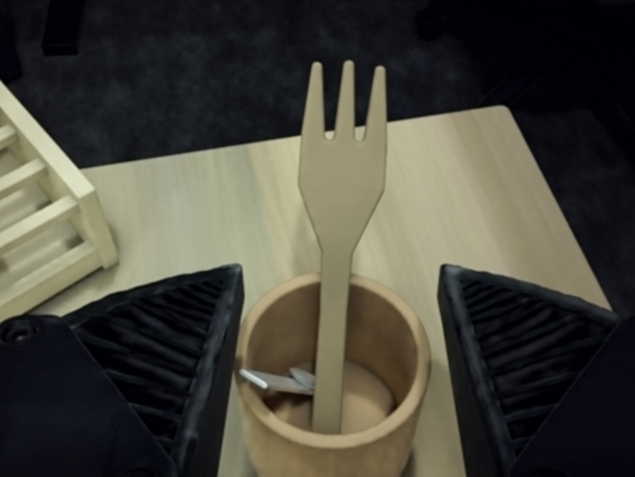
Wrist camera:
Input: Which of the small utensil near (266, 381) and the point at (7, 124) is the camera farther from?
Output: the point at (7, 124)
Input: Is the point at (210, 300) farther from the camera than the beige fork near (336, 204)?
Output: nope
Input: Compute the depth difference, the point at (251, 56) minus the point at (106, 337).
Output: 1495 millimetres
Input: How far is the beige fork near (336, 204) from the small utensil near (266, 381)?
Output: 56 millimetres
